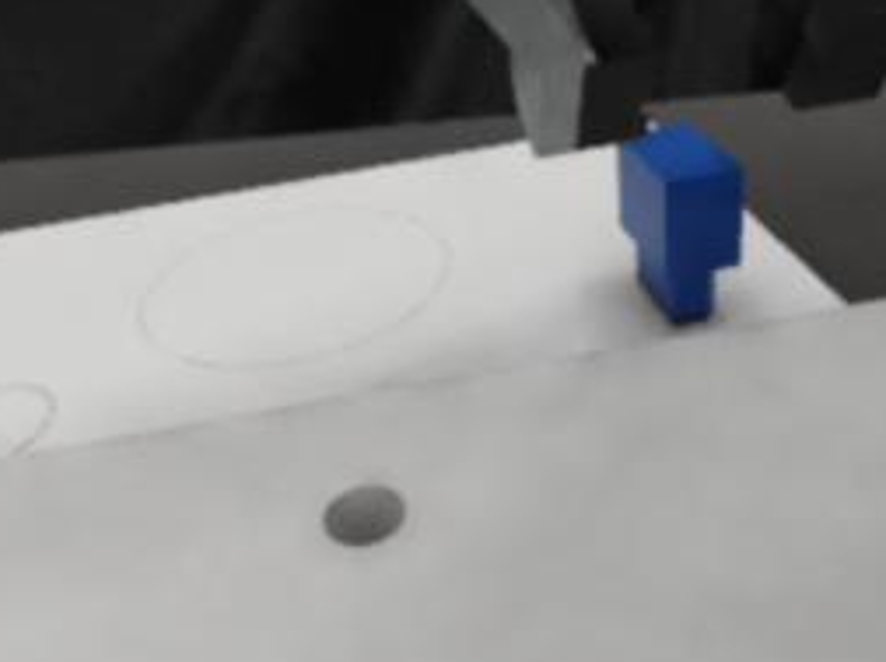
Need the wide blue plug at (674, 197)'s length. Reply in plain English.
Physically, the wide blue plug at (674, 197) is about 3.3 cm in length.
